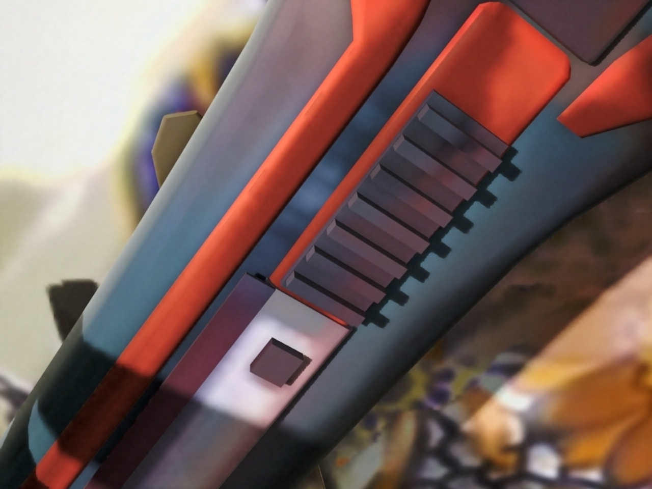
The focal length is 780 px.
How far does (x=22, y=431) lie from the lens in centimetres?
9.2

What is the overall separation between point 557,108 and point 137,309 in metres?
0.046

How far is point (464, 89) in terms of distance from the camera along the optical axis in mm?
68

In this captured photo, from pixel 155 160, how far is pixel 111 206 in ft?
0.036

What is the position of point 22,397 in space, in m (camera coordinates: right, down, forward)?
(-0.045, 0.023, 0.115)

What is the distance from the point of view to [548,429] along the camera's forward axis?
119mm

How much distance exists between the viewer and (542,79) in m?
0.069

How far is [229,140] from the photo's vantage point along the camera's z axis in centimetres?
7.2

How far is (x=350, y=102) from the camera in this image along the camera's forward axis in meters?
0.069

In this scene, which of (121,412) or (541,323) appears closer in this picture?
(121,412)

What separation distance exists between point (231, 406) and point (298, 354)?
0.010m

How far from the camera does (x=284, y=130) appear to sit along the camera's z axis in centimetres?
7.0

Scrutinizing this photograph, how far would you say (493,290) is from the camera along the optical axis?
4.18 inches

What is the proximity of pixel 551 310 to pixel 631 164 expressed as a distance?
1.46 inches

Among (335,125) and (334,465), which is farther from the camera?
(334,465)

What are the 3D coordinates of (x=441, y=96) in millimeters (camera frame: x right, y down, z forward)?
(10, -13, 68)

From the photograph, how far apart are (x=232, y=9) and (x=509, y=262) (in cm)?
4.1

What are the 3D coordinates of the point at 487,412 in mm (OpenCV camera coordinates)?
(24, 25, 117)

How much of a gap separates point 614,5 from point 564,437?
0.075m

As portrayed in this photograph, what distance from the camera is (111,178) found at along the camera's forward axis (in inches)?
3.83

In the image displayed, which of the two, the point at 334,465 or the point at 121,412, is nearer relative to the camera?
the point at 121,412
